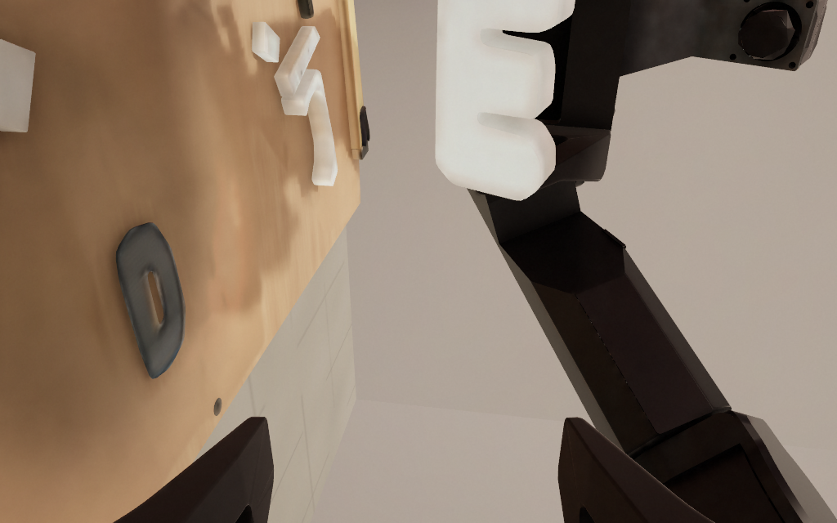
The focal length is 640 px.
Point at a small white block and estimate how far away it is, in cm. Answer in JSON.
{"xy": [267, 51], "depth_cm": 34.3}
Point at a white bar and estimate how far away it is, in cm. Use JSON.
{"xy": [285, 82], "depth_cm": 37.5}
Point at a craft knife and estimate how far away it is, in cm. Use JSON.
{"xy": [358, 144], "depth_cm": 55.5}
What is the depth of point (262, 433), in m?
0.108
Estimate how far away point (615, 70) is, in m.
0.241
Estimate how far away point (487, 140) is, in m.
0.185
